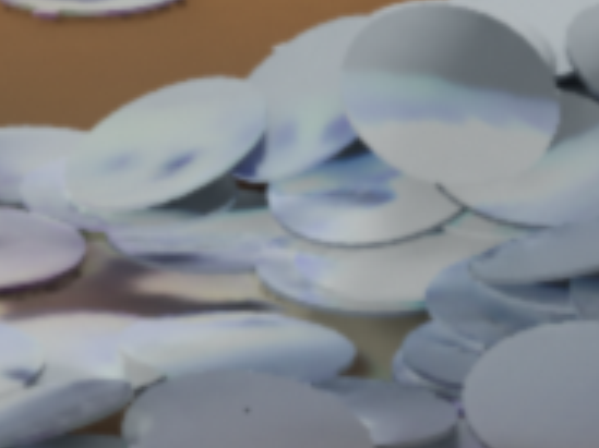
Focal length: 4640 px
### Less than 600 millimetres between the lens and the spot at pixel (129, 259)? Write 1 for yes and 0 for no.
0

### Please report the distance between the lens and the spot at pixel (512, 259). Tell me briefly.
About 1054 millimetres.

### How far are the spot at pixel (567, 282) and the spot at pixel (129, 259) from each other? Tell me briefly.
Looks like 113 millimetres.

